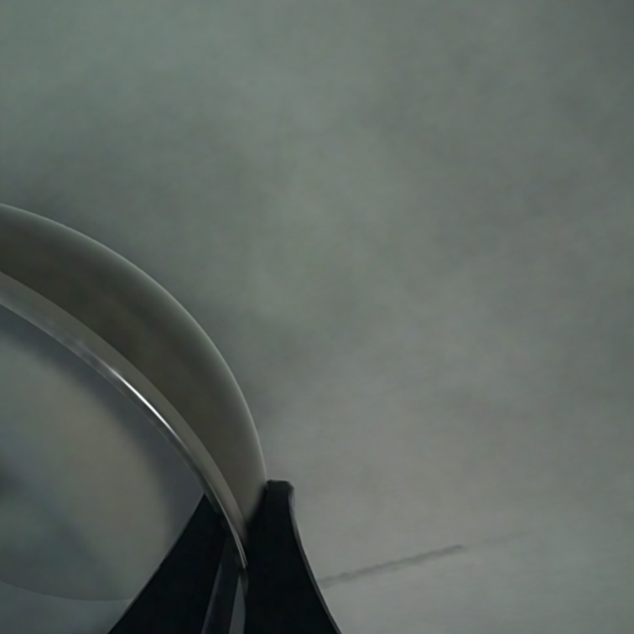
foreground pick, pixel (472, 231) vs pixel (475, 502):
Pixel (472, 231)
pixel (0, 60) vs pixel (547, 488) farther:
Pixel (547, 488)
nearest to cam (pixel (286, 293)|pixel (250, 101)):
Pixel (250, 101)
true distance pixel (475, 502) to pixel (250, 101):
13.2 cm
